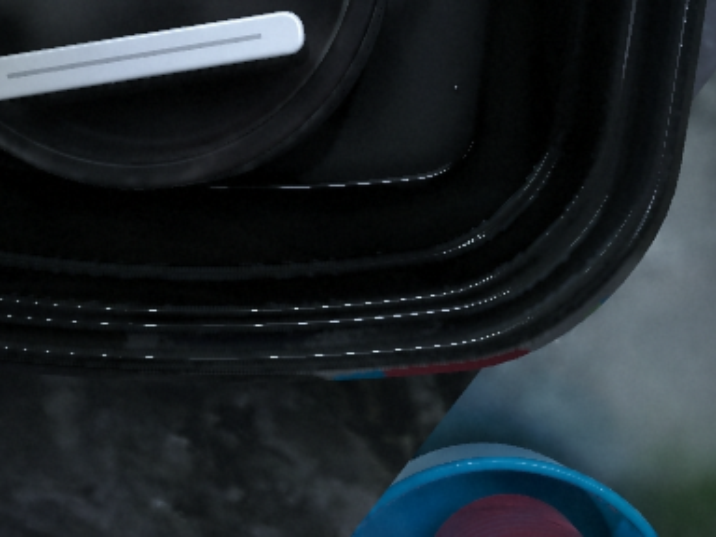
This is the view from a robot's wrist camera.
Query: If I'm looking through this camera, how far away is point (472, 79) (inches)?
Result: 6.4 in.
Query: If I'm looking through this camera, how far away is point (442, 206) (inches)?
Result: 5.9 in.
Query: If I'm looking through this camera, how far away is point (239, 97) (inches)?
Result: 5.9 in.
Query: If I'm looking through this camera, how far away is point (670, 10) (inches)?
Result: 4.4 in.
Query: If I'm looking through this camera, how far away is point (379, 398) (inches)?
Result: 6.8 in.
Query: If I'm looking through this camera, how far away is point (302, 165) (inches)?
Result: 6.5 in.
